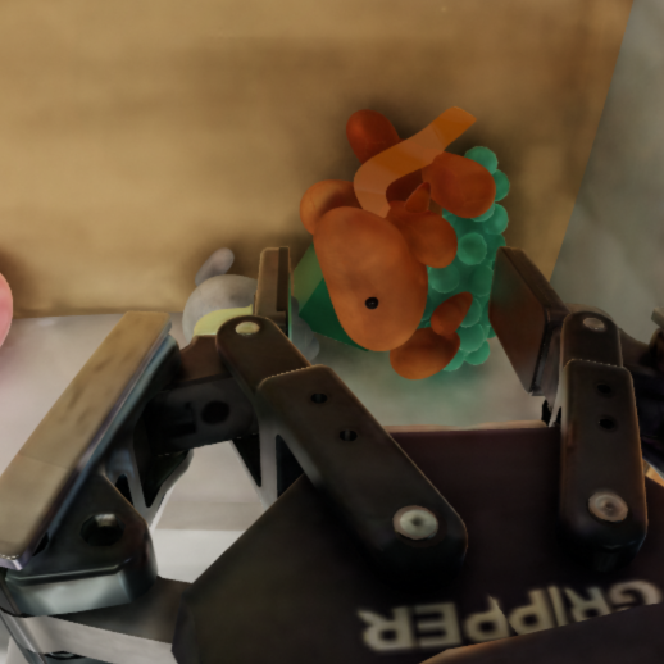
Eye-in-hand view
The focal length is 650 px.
Find the depth of the orange plush toy at (376, 245). I need it in inches. Answer in a sentence. -> That's 6.2 inches.
Looking at this photo, what's the depth of point (642, 573) in inches? Answer in a sentence. -> The depth is 2.8 inches.
what is distance of point (112, 413) to the camera
I need it in inches. Tell me briefly. -> About 3.6 inches from the camera.
From the camera, how far is point (18, 121) in inches? Answer in a sentence. -> Point (18, 121) sits about 7.2 inches away.
